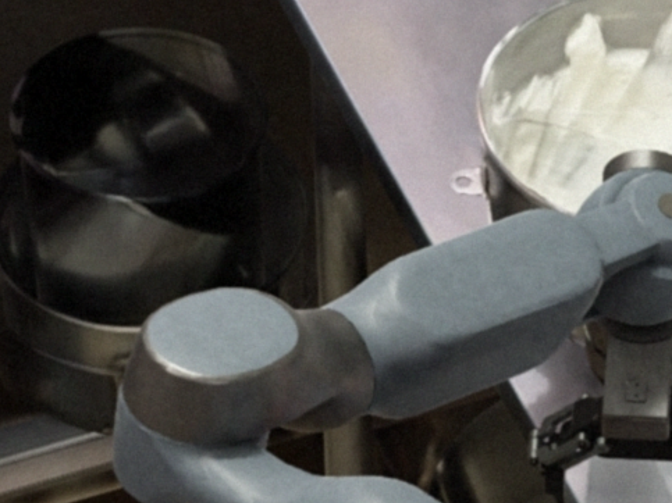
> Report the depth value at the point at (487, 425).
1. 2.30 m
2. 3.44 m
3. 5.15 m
3
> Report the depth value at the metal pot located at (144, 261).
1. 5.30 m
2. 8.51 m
1
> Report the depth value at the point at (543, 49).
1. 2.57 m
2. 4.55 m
2
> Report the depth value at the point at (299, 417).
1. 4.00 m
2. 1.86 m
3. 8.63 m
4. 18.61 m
1
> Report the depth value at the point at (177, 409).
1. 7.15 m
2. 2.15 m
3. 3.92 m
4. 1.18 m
3
